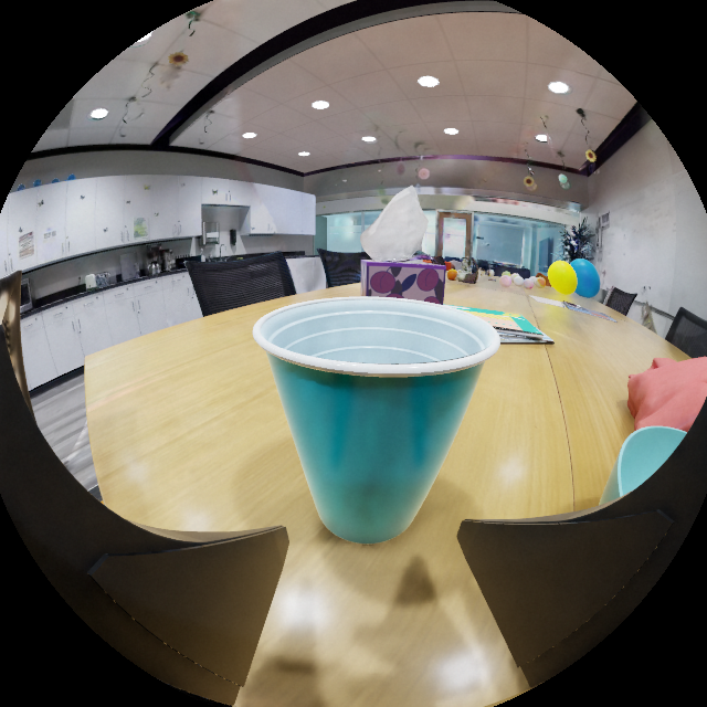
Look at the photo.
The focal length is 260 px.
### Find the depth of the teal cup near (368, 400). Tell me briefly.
The teal cup near (368, 400) sits about 6.8 cm away.

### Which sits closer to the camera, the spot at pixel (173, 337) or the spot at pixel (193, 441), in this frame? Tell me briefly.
The spot at pixel (193, 441) sits closer.

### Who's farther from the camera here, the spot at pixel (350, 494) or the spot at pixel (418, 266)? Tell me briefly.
I'd go with the spot at pixel (418, 266).

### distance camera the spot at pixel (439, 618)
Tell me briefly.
Around 7.3 cm.

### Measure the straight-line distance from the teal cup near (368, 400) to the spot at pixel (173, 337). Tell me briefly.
Estimated: 54.0 cm.

